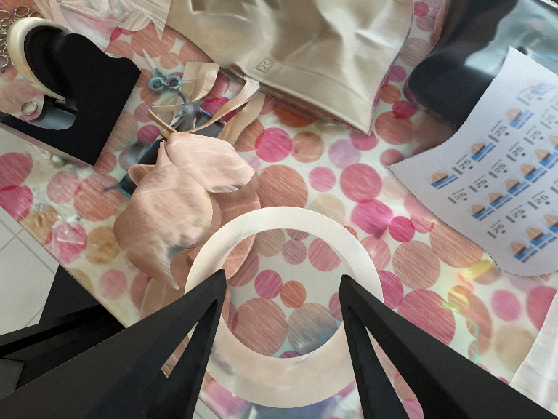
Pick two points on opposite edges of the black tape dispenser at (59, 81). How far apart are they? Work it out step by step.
Real span ≈ 14.5 cm
Edges: (29, 142), (82, 35)
Span in pixels = √((82 - 29)² + (142 - 35)²) = 119 px
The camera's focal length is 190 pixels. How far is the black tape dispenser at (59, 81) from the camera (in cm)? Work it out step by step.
Depth = focal length · real span / span in pixels = 190 · 14.5 / 119 = 23.2 cm
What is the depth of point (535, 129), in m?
0.254
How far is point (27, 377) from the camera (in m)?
0.377
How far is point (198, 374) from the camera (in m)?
0.079
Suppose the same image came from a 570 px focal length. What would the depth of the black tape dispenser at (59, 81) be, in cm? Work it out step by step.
Depth = focal length · real span / span in pixels = 570 · 14.5 / 119 = 69.5 cm
